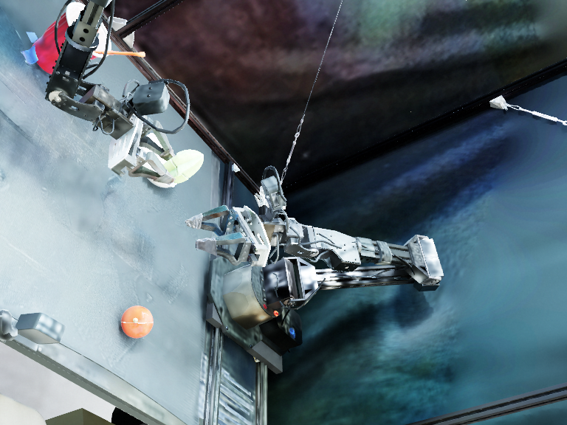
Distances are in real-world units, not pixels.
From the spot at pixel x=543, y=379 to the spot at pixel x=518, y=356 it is 0.2 feet.
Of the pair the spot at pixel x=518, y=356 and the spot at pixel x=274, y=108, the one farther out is the spot at pixel x=274, y=108.
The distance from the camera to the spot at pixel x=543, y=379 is 3.3 feet.
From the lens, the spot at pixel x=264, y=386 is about 4.2 feet away.
